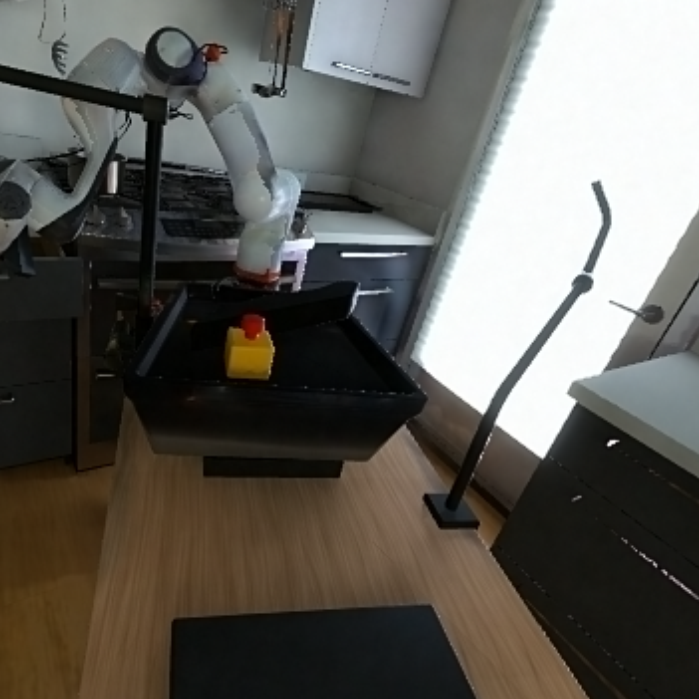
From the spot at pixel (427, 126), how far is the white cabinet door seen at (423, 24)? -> 37 cm
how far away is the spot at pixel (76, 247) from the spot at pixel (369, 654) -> 117 cm
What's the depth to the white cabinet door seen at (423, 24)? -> 193 cm
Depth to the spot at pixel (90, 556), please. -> 134 cm
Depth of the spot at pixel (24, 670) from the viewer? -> 106 cm
